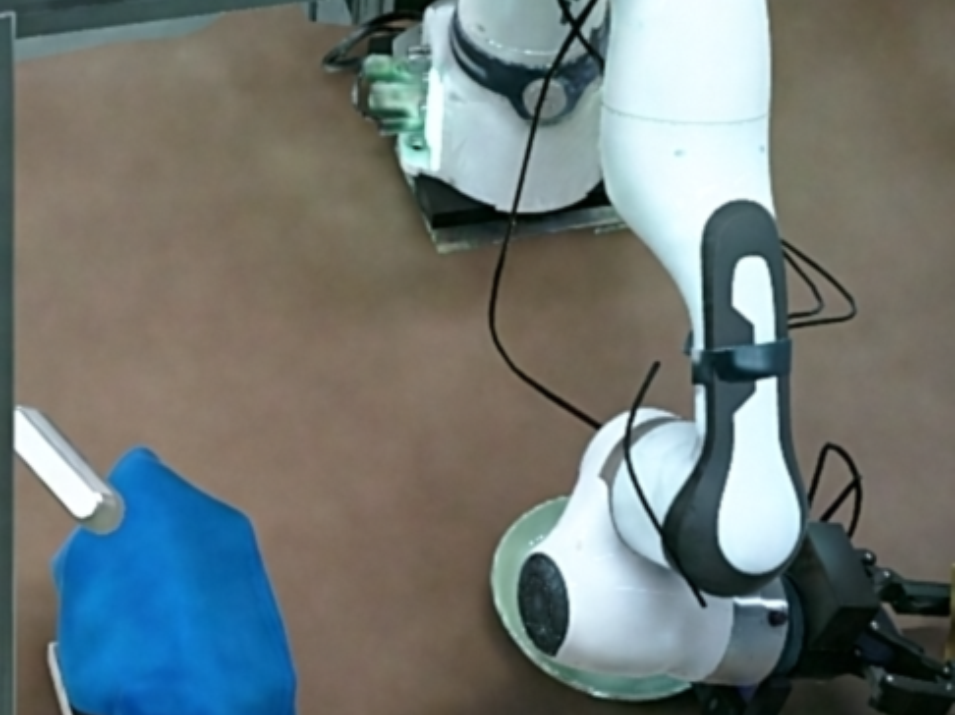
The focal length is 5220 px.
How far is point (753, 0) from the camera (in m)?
3.41
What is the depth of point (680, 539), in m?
3.41
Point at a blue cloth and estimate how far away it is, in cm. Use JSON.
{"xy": [205, 710], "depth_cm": 343.7}
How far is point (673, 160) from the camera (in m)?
3.41
